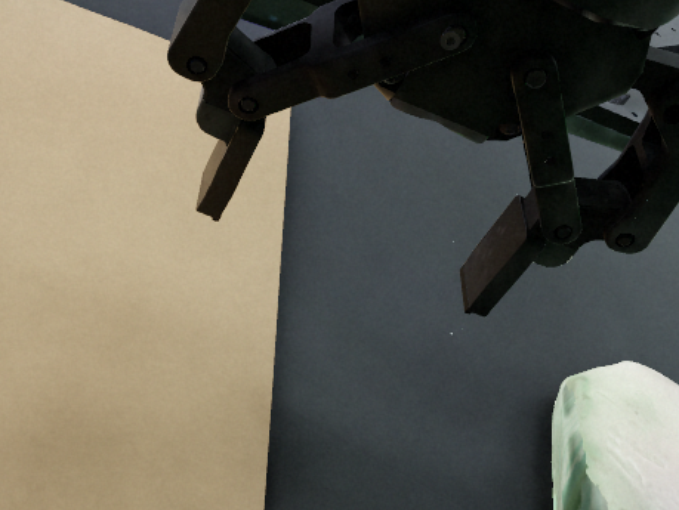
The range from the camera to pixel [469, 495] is 35.8cm.
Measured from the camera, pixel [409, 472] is 35.3cm away.
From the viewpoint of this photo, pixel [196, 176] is 41.2cm away.
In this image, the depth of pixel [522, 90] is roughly 25.0cm.
